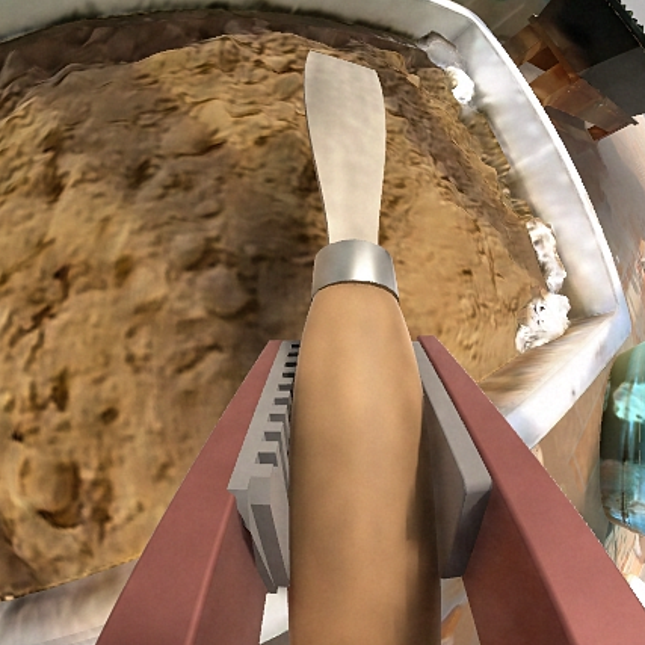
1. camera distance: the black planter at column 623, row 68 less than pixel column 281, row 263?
No
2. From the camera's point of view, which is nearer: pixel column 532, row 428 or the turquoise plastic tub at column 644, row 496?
Pixel column 532, row 428
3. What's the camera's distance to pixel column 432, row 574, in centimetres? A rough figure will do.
4 centimetres
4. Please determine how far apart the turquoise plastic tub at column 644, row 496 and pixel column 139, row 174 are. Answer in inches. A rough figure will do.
21 inches
